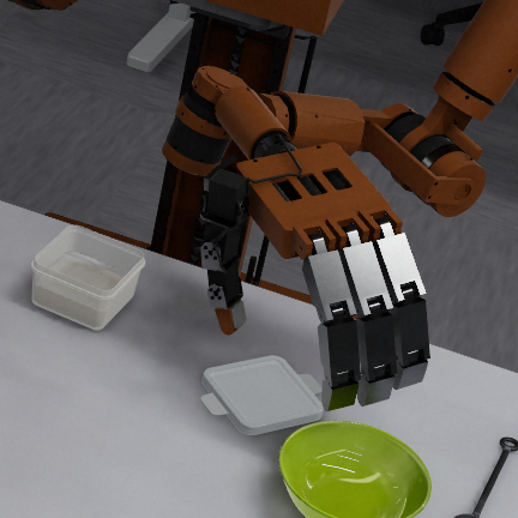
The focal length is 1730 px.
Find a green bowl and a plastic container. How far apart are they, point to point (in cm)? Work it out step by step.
Green bowl: at (385, 486), depth ≈ 171.0 cm
Plastic container: at (60, 301), depth ≈ 183.4 cm
Gap across the image ≈ 38.3 cm
Depth gap = 183.4 - 171.0 = 12.4 cm
Distance = √(gap across the image² + depth gap²) = √(38.3² + 12.4²) = 40.3 cm
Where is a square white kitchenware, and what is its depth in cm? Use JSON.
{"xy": [261, 408], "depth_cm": 177.3}
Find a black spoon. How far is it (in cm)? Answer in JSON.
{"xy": [491, 483], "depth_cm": 174.2}
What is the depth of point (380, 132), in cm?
204.9
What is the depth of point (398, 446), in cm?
171.3
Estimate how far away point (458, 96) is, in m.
2.012
